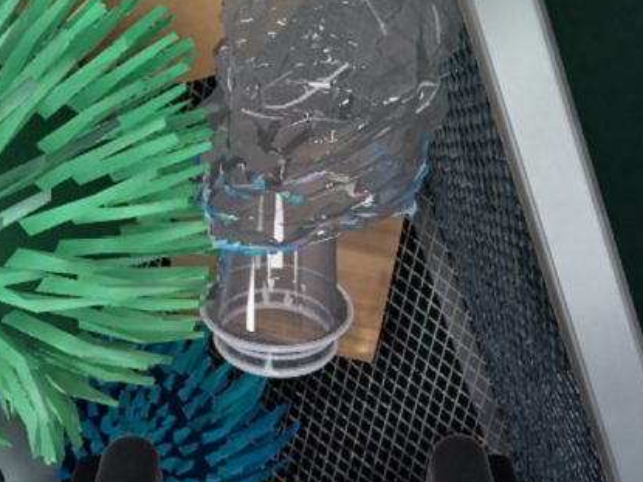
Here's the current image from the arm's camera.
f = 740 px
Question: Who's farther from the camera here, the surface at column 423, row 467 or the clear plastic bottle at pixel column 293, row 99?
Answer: surface at column 423, row 467

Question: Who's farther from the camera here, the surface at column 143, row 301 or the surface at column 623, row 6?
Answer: surface at column 623, row 6

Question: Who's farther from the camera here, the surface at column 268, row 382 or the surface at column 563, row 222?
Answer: surface at column 268, row 382

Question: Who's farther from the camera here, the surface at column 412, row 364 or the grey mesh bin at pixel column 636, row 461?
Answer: surface at column 412, row 364

